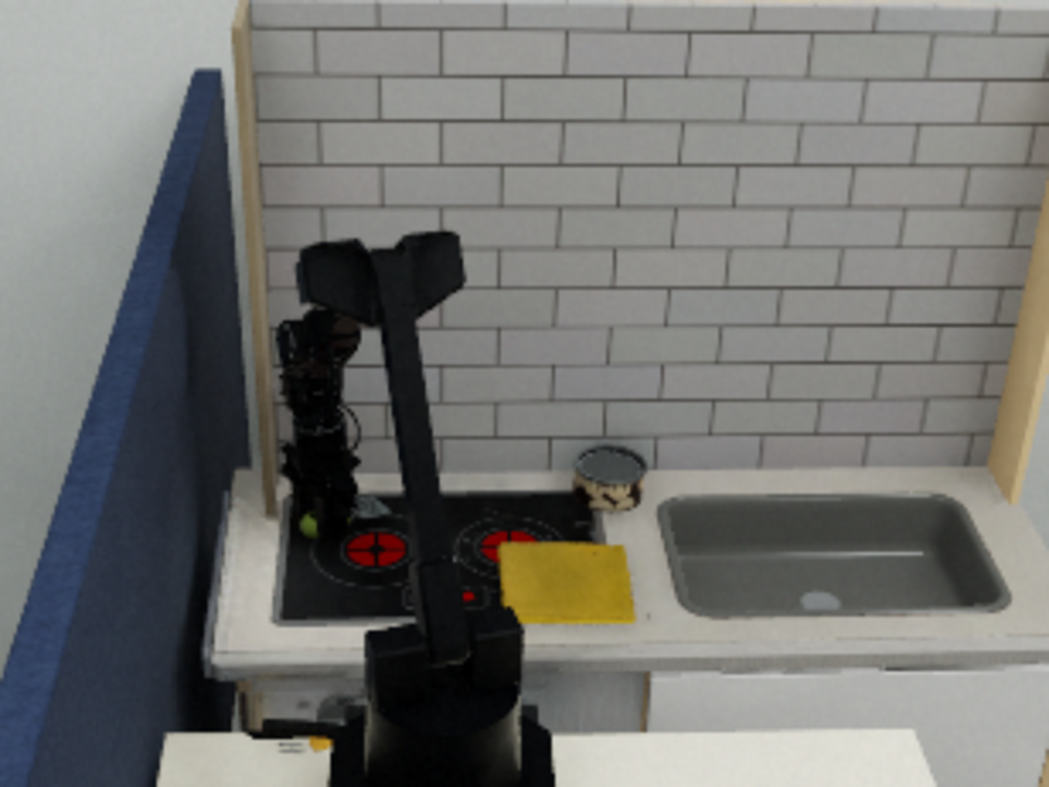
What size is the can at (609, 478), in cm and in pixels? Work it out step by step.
Actual size ≈ 6.1 cm
Edge pixels: (575, 474), (643, 482)
Size in the image = √((643 - 575)² + (482 - 474)²) = 68 px
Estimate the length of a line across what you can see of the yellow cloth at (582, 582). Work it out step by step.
Actual size ≈ 10.9 cm
Edge pixels: (501, 582), (630, 582)
Size in the image = 630 - 501 = 129 px
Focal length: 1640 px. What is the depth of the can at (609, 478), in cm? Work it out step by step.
Depth = focal length · actual size / size in the image = 1640 · 6.1 / 68 = 147.1 cm
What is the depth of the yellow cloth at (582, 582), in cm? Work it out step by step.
Depth = focal length · actual size / size in the image = 1640 · 10.9 / 129 = 138.6 cm
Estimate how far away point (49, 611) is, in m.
0.932
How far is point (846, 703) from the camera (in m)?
1.355
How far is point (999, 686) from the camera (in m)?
1.357
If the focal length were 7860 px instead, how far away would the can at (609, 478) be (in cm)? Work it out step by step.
Depth = focal length · actual size / size in the image = 7860 · 6.1 / 68 = 705.1 cm
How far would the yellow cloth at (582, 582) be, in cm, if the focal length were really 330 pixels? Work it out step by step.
Depth = focal length · actual size / size in the image = 330 · 10.9 / 129 = 27.9 cm
